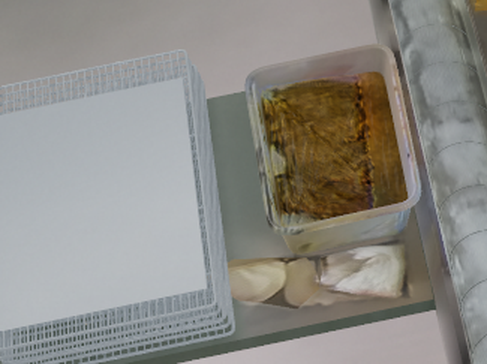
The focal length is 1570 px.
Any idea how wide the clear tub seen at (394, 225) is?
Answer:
28 cm
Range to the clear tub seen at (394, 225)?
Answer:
277 cm
